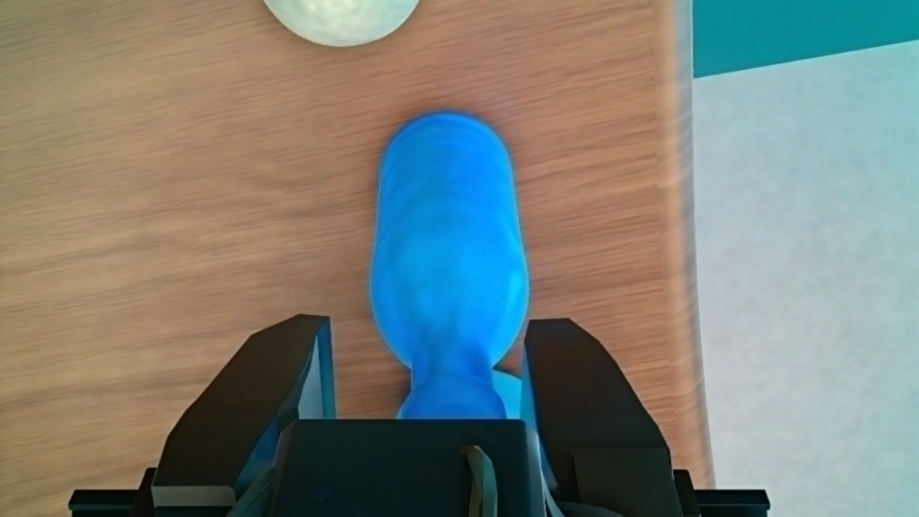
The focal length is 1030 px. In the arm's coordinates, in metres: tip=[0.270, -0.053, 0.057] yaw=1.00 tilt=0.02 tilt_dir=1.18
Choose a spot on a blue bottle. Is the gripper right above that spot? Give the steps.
Blue bottle: pixel (448, 179)
Spot straight below the gripper: (427, 161)
Gap right in the picture ≈ 0.005 m
Gap up in the picture ≈ 0.015 m
Picture right, in the arm's axes = (cos(yaw), sin(yaw)) = (cos(1.00), sin(1.00)) = (0.540, 0.841)
Picture up, in the arm's axes = (-sin(yaw), cos(yaw)) = (-0.841, 0.540)
Move = gap right × picture right + gap up × picture up = 0.005 × (0.540, 0.841) + 0.015 × (-0.841, 0.540) = (-0.010, 0.012) m
Target = tip + move = (0.270, -0.053) + (-0.010, 0.012) = (0.260, -0.041) m
Length of the move = √((-0.010)² + 0.012²) = 0.016 m
Lined up (within 0.02 m)? 0.016 < 0.02, so yes
